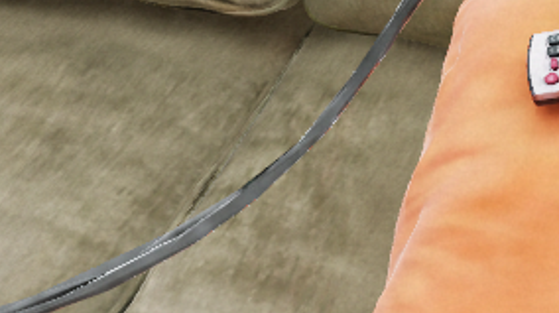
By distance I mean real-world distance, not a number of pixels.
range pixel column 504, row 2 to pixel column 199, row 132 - 36 cm
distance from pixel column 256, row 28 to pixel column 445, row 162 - 47 cm
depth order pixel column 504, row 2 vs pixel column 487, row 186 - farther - pixel column 504, row 2
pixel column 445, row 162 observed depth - 60 cm
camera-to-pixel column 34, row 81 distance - 103 cm
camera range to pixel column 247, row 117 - 96 cm
